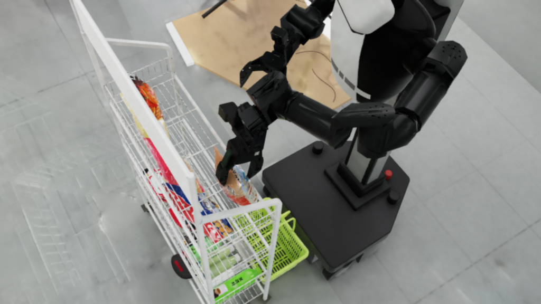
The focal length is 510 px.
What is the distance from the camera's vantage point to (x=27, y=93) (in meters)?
2.902

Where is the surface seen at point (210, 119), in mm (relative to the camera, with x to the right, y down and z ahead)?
(-338, -183, 2883)

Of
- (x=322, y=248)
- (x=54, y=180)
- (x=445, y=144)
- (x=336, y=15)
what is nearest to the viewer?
(x=336, y=15)

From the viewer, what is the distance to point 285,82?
1216 mm

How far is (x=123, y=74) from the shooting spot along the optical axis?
3.864ft

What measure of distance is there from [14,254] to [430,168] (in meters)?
2.153

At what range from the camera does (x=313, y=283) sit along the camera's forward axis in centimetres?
242.4

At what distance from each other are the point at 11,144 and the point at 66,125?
0.957 ft

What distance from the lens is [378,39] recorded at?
1.345m

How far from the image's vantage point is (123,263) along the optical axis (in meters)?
2.421

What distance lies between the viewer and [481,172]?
2.803 meters

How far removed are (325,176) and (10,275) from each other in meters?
1.534

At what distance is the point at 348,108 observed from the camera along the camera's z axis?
113.8cm

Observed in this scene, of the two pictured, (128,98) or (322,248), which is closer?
(128,98)

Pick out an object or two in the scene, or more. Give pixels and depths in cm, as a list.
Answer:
- snack rack [118, 68]: 119.1 cm
- green basket [302, 255]: 235.7 cm

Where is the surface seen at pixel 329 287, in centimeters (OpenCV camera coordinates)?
(27.8, 64.2, 241.7)

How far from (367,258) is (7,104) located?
6.982ft

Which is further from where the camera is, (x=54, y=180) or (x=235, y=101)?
(x=235, y=101)
